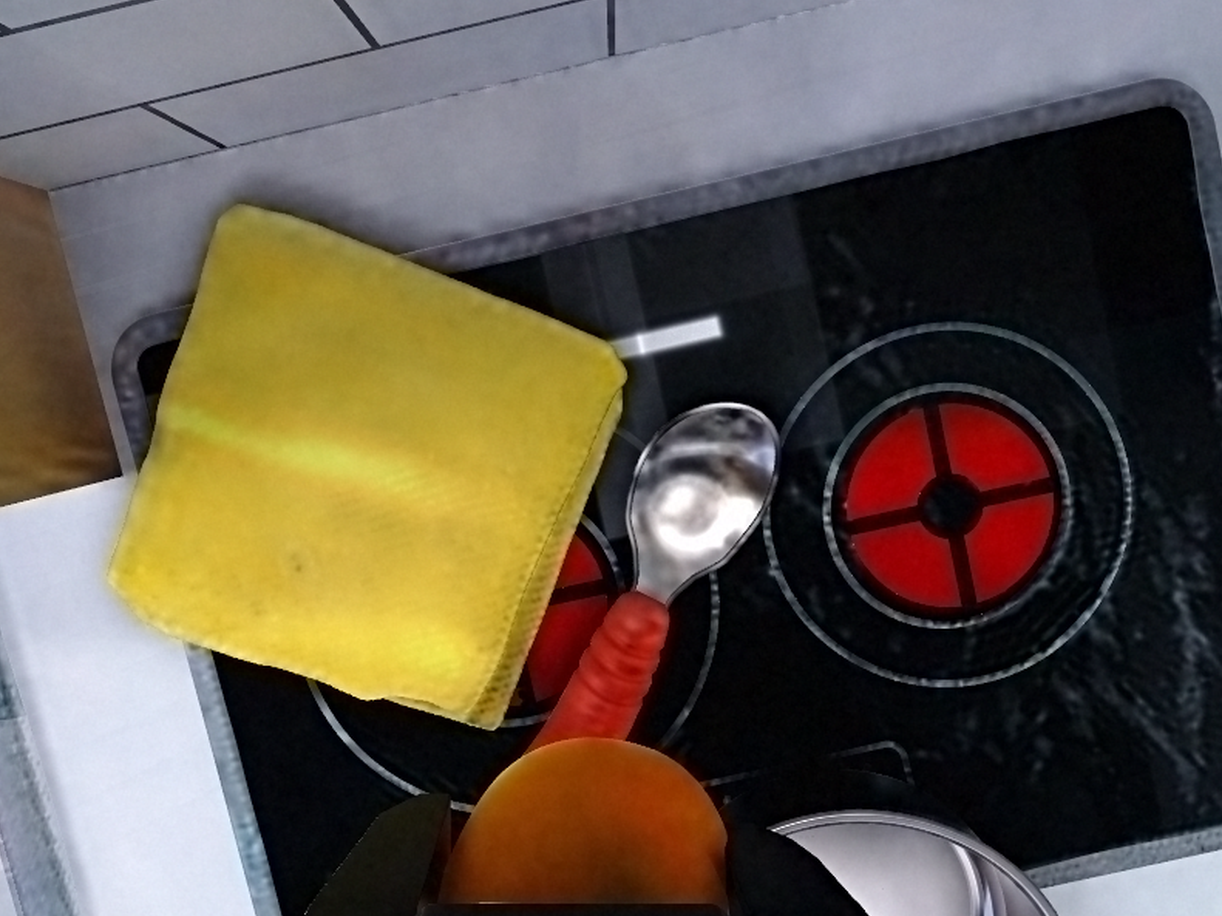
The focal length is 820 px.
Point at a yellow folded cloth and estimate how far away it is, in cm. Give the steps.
Location: (317, 474)
Edges: (159, 402), (572, 538)
Size in pixels = √((572 - 159)² + (538 - 402)²) = 435 px
True size ≈ 10.5 cm
Distance = focal length · true size / size in pixels = 820 · 10.5 / 435 = 19.8 cm
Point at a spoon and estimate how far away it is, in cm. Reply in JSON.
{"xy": [731, 478], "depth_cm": 20.0}
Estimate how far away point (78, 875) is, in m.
0.21
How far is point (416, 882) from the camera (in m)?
0.10
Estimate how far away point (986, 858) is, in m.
0.17
